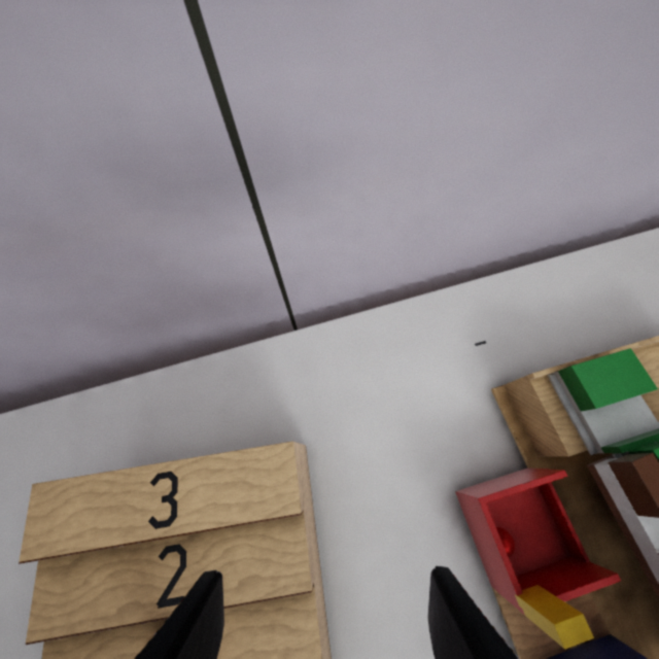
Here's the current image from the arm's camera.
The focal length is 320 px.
Operator: how far left right up down to get on pixel (131, 223)
[cm] Answer in a sentence.
Robot: I'd say 10.6 cm left and 13.2 cm up.
Operator: Pixel (436, 66), relative to the gripper: left side or right side? Tell me briefly.
Robot: Right, as far as I can tell.
Operator: By how much, and which way, is pixel (617, 504) off to the side of the gripper in cm? Tell me briefly.
Robot: 17.3 cm right.
Operator: Should the arm shift up or down, in the image from its camera, to be aimed at pixel (436, 66)? Tell me briefly.
Robot: Up.
Operator: Estimate the distance between the camera and pixel (617, 504). [cm] Tell me briefly.
Robot: Roughly 19.0 cm from the viewpoint.
Operator: In the direction the gripper is pointing, how far off is pixel (436, 66) in cm? Tell me briefly.
Robot: 6.6 cm from the fingertips.
